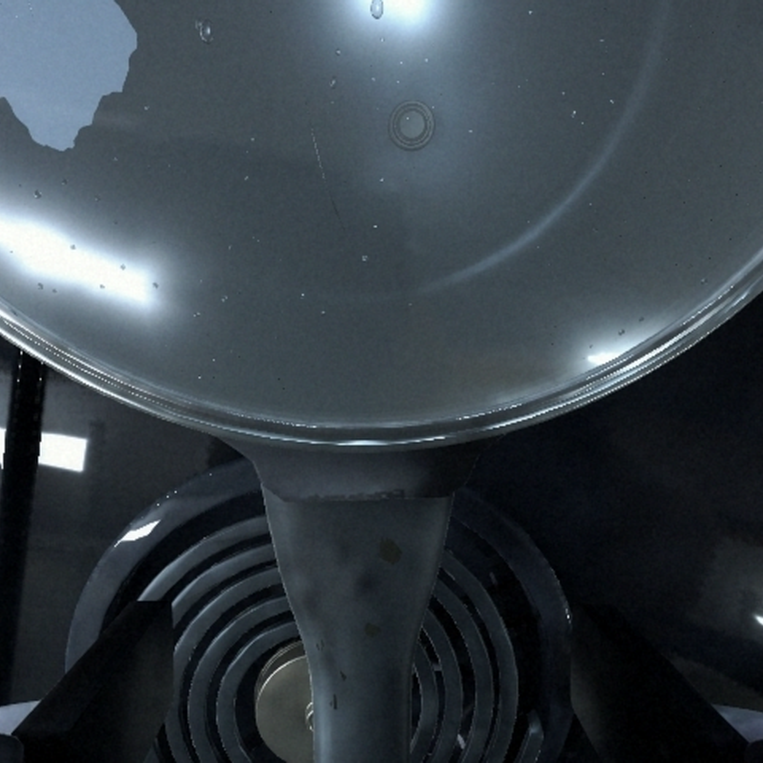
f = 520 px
1. In 3D, how far are the fingertips from the point at <542, 692>? Roughly is fine.
0.18 m
2. Which way and how far, horizontally and vertically, to line the fingers up with the point at <275, 433>? Roughly is fine.
Left: 0.02 m / up: 0.04 m
3. The point at <275, 433>: still ahead of the fingertips after they advance 0.03 m in the direction they face?
No
